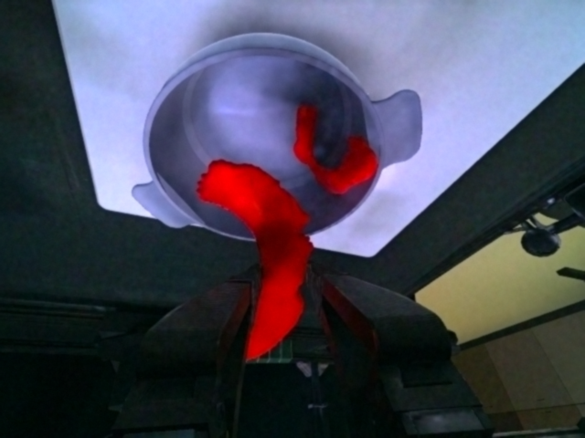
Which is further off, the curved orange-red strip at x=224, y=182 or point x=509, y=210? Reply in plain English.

Of the curved orange-red strip at x=224, y=182 and point x=509, y=210, the more remote from the camera is point x=509, y=210.

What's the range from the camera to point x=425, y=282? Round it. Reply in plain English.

The z-distance from the camera to point x=425, y=282 is 39 centimetres.

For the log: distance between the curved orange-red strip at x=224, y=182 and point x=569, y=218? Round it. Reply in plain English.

The Euclidean distance from the curved orange-red strip at x=224, y=182 to point x=569, y=218 measures 31 centimetres.

